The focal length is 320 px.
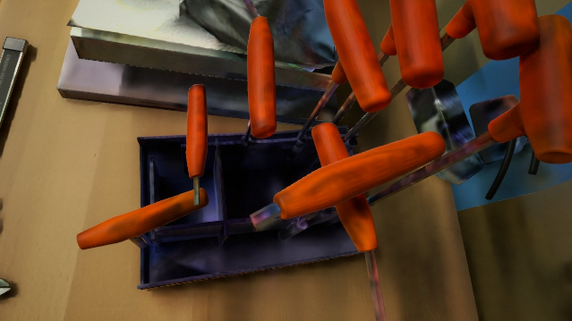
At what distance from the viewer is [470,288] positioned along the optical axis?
1.153 feet

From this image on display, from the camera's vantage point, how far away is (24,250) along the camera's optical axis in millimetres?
260

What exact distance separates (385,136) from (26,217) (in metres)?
0.36

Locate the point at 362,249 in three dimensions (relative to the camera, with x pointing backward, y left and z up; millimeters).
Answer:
(-158, -38, -44)

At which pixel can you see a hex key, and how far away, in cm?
(159, 218), 19.3 cm

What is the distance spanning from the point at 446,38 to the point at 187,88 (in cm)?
24.4

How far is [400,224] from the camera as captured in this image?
1.167 feet

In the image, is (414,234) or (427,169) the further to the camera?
(414,234)

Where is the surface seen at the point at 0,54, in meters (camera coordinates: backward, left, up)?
(-0.307, 0.271, 0.100)

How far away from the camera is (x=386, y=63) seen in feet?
1.42

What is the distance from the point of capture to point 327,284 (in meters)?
0.31

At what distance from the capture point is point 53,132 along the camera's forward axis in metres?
0.29

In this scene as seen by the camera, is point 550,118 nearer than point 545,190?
Yes

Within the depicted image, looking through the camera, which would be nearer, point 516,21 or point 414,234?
point 516,21

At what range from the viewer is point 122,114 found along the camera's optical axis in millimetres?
318

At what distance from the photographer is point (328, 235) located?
0.33 metres

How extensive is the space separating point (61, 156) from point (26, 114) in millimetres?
52

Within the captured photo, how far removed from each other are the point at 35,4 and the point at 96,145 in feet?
0.56
